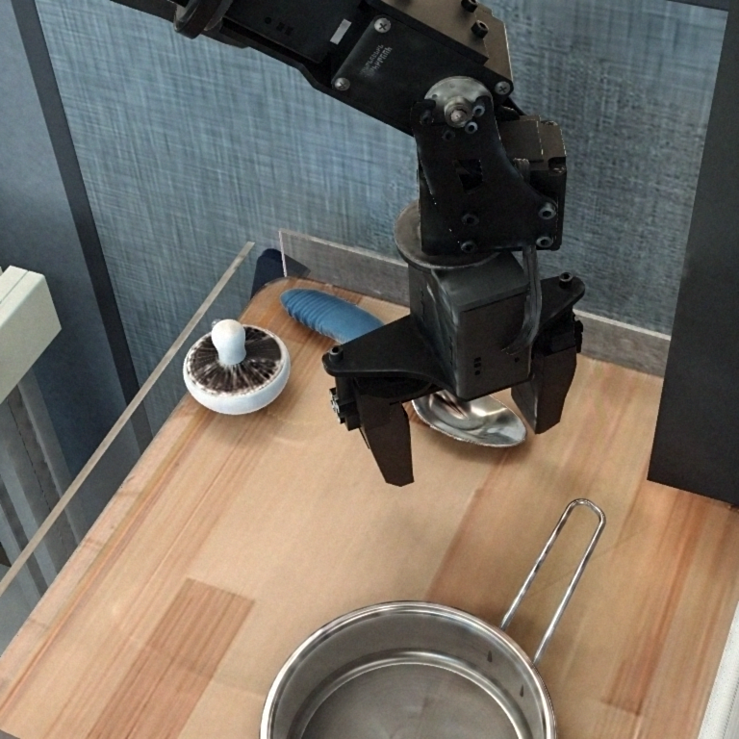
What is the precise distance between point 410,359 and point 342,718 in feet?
0.43

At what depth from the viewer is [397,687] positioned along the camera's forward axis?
45.2 cm

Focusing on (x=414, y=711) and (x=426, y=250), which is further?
(x=414, y=711)

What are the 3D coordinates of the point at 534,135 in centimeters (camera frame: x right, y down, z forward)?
(5.1, -7.3, 39.1)

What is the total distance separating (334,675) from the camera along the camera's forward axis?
0.45 meters

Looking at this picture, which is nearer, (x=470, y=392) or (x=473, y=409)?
(x=470, y=392)

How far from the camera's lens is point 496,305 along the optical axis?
0.40 m

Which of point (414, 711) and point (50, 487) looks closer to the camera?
point (414, 711)

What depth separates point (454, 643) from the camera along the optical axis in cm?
45.0

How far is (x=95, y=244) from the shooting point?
27.38 inches

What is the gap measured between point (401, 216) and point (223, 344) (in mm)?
130

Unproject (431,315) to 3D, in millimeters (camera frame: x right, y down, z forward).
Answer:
(21, -18, 424)

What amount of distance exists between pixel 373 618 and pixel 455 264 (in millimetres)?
130

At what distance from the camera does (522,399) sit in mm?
493

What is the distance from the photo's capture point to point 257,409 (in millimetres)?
535

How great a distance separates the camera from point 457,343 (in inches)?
15.97

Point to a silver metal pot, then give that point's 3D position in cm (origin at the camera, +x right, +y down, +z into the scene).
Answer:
(399, 648), at (1.1, 10.2, 45.8)

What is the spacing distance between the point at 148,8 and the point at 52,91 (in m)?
0.26
